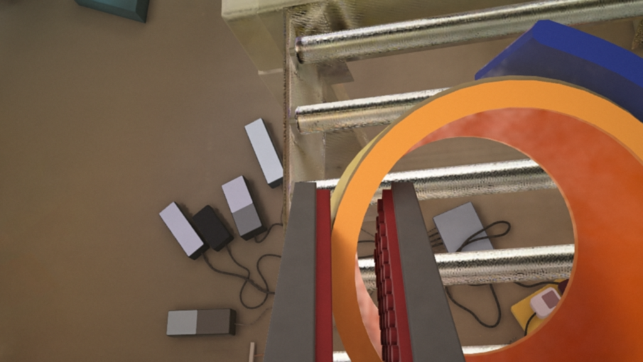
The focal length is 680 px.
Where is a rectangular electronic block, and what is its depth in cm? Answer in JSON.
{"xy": [242, 193], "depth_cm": 131.5}
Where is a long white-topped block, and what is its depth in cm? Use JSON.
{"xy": [259, 133], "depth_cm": 135.4}
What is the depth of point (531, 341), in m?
0.192
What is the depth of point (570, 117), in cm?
14.0
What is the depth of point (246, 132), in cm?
136.4
